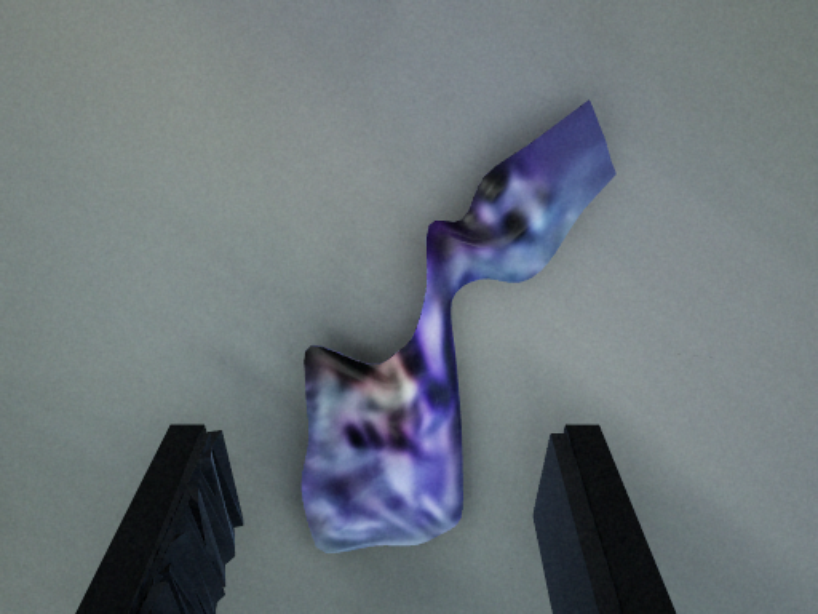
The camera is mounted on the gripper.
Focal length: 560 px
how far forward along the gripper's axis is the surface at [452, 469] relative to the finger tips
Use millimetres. Roughly 17 mm.
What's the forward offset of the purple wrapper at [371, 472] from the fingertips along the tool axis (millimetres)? Roughly 14 mm ahead of the tips.
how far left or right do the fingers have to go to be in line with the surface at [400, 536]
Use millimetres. Close to 2 mm right.
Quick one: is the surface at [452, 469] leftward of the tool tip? No
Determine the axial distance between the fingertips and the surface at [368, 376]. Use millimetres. Something like 22 mm.
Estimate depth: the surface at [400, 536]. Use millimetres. It's roughly 146 mm from the lens.
